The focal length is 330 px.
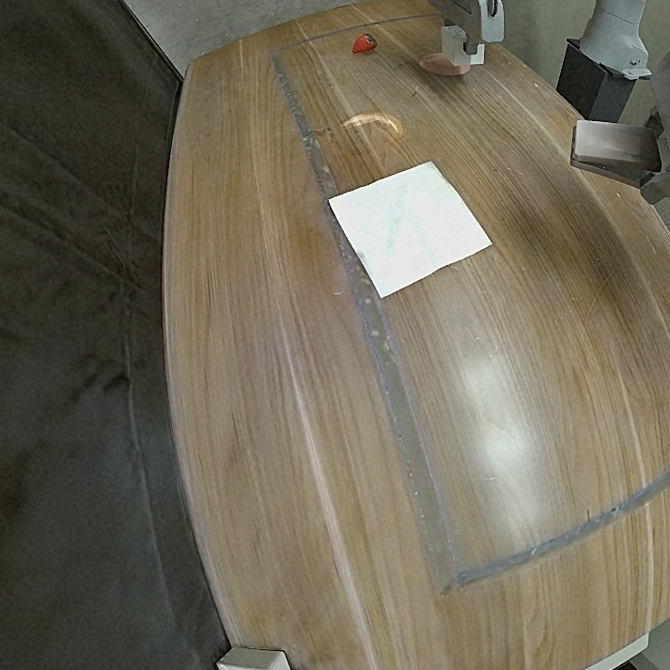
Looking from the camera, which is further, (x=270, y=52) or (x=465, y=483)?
(x=270, y=52)

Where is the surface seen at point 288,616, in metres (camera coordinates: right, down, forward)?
(-0.052, 0.313, 0.272)

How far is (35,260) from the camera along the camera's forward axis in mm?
210

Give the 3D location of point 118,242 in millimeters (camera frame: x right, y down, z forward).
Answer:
(-277, -117, 352)

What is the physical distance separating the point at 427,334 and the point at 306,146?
1.109 ft

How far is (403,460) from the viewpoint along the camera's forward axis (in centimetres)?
30.2

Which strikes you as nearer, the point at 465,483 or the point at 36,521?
the point at 36,521

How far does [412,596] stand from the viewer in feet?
0.843

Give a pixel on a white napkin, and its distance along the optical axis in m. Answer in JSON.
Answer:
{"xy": [438, 240], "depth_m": 0.355}

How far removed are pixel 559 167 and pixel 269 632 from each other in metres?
0.704

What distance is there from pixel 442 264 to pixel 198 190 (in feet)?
1.294

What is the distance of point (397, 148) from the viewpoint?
411mm

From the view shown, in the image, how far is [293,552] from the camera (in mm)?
295

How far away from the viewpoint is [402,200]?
1.250 feet

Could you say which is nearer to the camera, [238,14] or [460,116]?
[460,116]

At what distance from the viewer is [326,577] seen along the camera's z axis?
28.1 centimetres

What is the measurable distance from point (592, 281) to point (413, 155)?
0.284 m

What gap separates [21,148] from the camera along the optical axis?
0.620 feet
